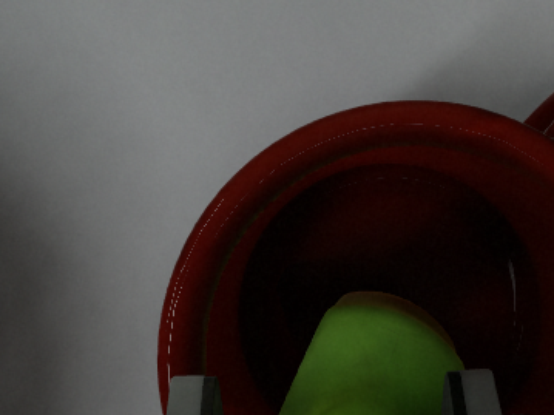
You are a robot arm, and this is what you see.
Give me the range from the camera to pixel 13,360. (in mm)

250 millimetres

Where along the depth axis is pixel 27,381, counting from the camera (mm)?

250 millimetres

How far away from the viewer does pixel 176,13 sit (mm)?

248 millimetres

